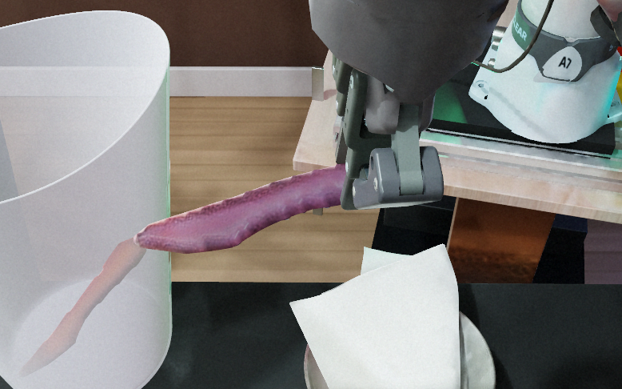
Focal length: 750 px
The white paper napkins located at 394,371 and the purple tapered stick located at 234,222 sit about 31 cm from each other.
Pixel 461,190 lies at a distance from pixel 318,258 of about 89 cm.
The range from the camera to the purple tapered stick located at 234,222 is 44 cm.
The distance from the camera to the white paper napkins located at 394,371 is 69 cm.
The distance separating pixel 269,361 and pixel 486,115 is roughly 41 cm.
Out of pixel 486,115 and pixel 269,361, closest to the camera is pixel 269,361.
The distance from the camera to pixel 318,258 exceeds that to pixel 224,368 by 104 cm.
